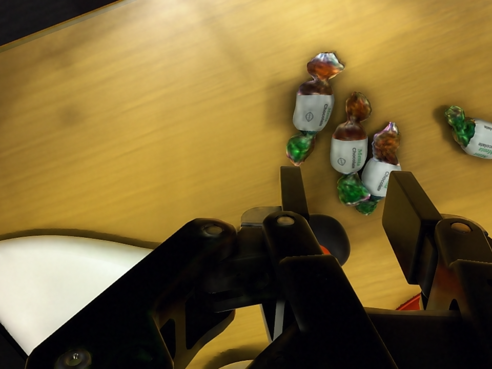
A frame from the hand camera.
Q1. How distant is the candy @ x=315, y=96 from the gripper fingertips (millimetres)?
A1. 103

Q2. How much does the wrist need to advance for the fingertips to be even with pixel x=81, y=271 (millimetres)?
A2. 92

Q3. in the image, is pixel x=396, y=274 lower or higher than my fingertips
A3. Lower.

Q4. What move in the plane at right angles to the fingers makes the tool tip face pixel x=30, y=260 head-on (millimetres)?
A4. left by 169; down by 92

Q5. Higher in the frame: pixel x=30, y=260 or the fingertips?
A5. The fingertips.

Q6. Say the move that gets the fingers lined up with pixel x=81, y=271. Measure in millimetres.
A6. left by 139; down by 99

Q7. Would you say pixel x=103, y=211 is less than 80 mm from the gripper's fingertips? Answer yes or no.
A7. No.

